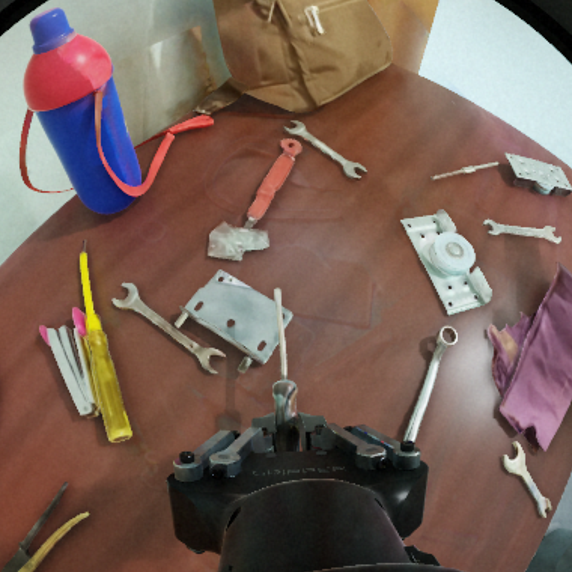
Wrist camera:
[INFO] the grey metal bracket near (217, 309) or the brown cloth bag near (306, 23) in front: the grey metal bracket
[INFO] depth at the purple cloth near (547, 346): 28.3 centimetres
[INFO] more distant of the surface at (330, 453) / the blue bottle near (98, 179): the blue bottle near (98, 179)
